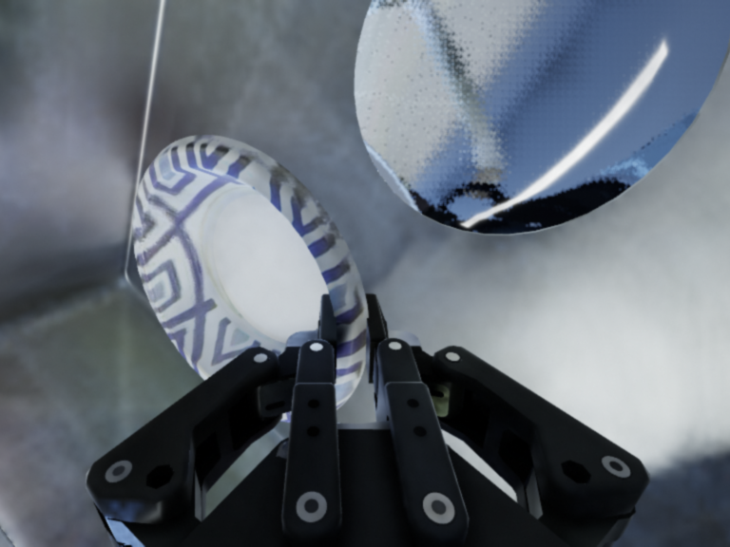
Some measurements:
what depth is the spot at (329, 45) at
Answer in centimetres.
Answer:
Roughly 15.2 cm.
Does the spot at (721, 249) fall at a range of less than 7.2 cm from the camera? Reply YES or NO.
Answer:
NO.
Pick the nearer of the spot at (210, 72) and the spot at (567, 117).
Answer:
Looks like the spot at (567, 117).
